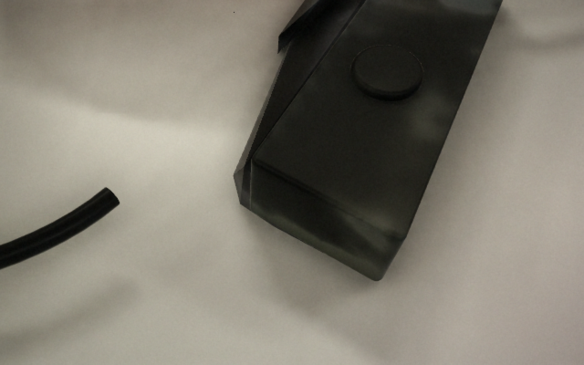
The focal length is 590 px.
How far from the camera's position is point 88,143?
17.1 centimetres

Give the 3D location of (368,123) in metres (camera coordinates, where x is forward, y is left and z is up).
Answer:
(0.145, -0.019, 0.014)

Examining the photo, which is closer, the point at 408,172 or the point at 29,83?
the point at 408,172

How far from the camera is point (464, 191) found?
16.8 centimetres

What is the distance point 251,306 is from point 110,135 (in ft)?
0.221

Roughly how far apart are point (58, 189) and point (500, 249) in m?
0.120

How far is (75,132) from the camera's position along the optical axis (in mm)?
173

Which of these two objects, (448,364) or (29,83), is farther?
(29,83)

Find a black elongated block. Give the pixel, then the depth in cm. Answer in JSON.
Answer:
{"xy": [344, 116], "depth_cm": 14.6}

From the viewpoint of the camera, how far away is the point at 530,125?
0.183 m

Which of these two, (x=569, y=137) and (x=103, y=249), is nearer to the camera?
(x=103, y=249)

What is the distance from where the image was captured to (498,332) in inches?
5.71

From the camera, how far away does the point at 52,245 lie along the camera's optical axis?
0.436 feet

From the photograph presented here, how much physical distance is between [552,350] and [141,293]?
10.1cm

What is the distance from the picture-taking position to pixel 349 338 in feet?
0.466

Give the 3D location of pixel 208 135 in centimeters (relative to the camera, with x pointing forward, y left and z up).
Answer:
(17.5, 2.5, 1.4)

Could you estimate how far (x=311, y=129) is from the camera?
144 millimetres

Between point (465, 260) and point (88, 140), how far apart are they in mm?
111
